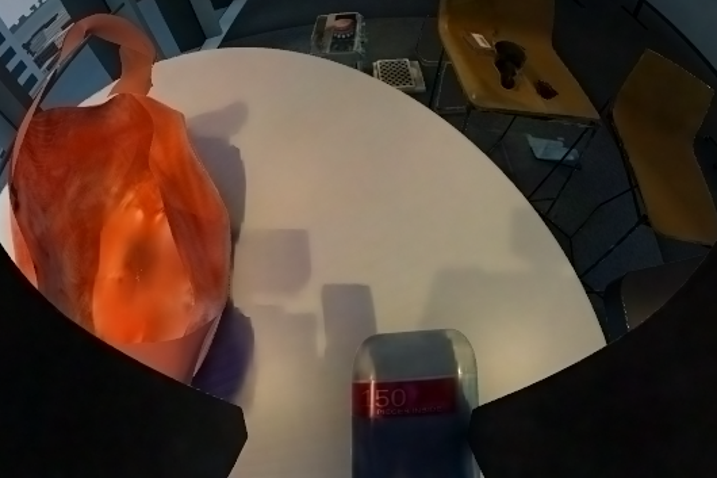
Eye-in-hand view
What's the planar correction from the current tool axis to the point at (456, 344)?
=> 29 mm right, then 19 mm up
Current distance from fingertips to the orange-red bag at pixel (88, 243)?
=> 256 mm
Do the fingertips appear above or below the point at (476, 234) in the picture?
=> below
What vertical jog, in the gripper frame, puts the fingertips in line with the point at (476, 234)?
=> 46 mm up
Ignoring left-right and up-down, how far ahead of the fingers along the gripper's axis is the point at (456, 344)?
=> 14 mm
